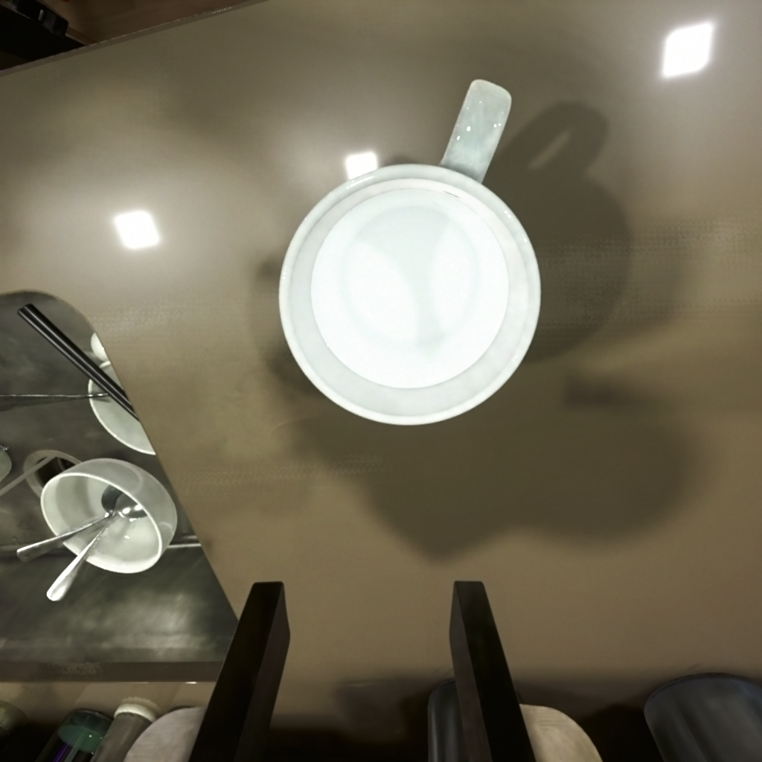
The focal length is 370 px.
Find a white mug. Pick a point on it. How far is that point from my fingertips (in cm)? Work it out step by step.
Where the fingertips would meet: pixel (369, 601), depth ≈ 9.8 cm
White mug: pixel (428, 333), depth ≈ 15.8 cm
Forward = object depth - fingertip depth = 15.8 - 9.8 = 6.0 cm
Right of the fingertips ≈ 2.3 cm
Down from the fingertips ≈ -7.8 cm
Total distance = √(forward² + right² + down²) = √(6.0² + 2.3² + (-7.8)²) = 10.1 cm
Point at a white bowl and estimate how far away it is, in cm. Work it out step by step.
Pixel: (106, 490)
Edges: (56, 476), (165, 549)
Apparent size = √((165 - 56)² + (549 - 476)²) = 131 px
Actual size ≈ 15.7 cm
Depth = focal length · actual size / apparent size = 370 · 15.7 / 131 = 44.3 cm
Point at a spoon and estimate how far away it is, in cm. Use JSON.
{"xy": [32, 550], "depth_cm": 49.0}
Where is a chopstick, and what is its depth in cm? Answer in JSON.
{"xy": [59, 347], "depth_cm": 34.7}
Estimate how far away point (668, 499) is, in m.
0.239
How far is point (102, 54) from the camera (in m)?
0.166
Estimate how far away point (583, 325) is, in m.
0.197
